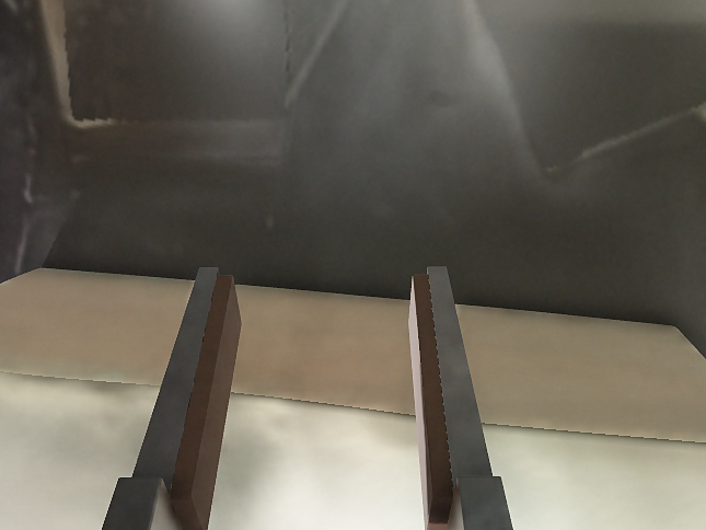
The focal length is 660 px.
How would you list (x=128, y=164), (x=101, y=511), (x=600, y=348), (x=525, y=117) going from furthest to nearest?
(x=128, y=164) > (x=525, y=117) > (x=600, y=348) > (x=101, y=511)

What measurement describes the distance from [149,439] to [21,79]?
0.691 ft

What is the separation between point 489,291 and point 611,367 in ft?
0.198

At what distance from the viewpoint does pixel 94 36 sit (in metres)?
0.249

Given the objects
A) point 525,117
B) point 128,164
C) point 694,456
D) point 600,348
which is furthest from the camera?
point 128,164

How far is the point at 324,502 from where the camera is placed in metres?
0.172

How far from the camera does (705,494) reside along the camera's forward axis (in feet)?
0.501

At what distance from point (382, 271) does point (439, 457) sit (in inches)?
5.92

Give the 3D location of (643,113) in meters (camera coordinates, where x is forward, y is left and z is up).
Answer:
(0.220, -0.097, 0.051)

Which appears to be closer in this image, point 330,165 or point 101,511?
point 101,511

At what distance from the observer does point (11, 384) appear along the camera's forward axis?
6.89 inches

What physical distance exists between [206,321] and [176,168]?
5.88 inches

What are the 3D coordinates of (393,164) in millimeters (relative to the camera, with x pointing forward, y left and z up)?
(239, -15, 36)

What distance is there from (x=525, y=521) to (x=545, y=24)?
15.6 centimetres

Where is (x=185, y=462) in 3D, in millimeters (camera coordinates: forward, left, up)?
(100, 25, -30)

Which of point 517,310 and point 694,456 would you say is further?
point 517,310

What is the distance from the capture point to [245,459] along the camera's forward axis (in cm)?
17.2

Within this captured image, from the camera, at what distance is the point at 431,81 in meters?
0.230

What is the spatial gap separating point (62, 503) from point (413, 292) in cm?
12.5

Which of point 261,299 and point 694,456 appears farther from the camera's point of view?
point 261,299

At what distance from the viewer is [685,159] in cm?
22.1

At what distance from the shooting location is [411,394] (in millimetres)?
169

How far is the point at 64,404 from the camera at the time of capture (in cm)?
17.4
